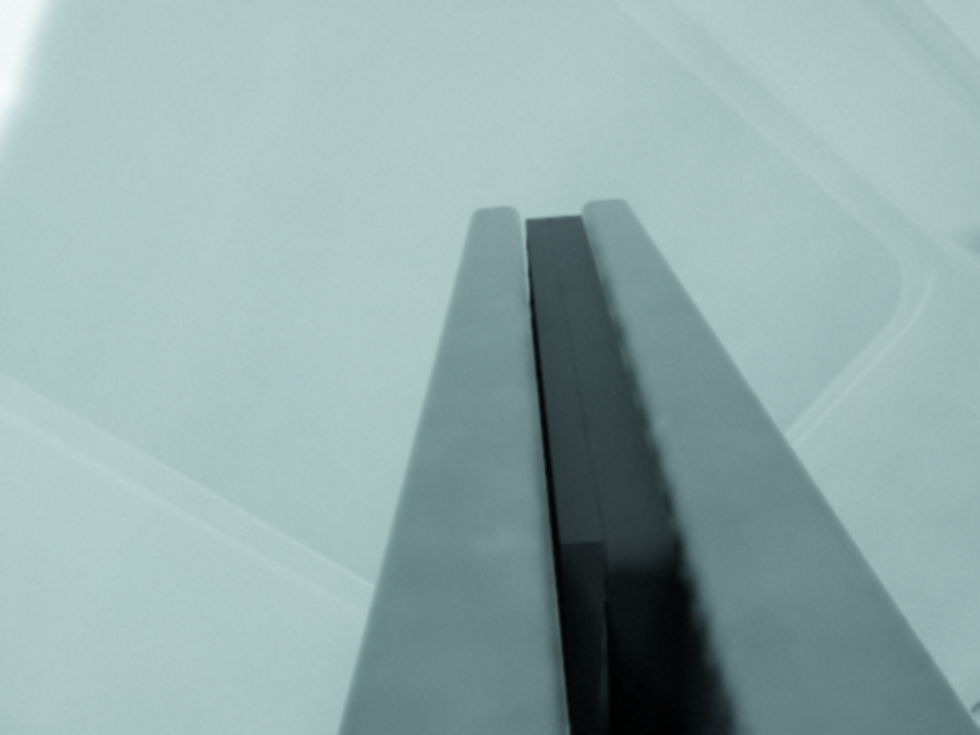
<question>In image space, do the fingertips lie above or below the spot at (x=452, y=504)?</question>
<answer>Above.</answer>
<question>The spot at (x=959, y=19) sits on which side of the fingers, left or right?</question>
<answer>Right.</answer>
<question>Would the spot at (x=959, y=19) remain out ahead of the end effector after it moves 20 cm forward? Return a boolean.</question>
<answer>False</answer>
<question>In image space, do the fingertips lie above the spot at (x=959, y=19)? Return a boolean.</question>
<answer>False.</answer>
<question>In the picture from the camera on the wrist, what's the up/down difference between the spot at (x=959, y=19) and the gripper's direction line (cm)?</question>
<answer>Up by 2 cm.</answer>
